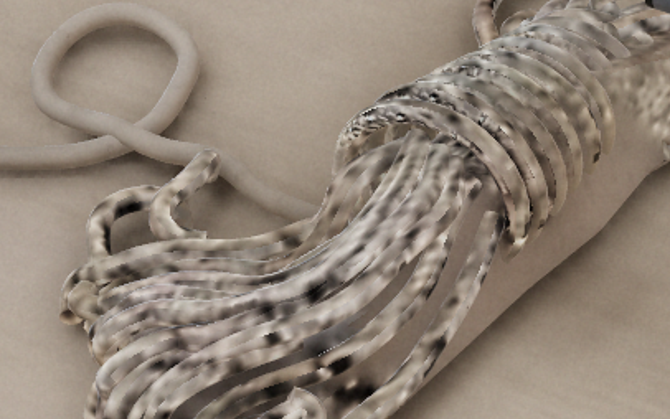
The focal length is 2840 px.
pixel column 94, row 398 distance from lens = 0.529 m
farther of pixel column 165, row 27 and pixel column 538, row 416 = pixel column 165, row 27
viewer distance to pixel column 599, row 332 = 0.561 m
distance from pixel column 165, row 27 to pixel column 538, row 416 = 0.141 m
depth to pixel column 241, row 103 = 0.618 m
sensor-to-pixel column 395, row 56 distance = 0.631 m
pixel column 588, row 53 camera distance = 0.580 m
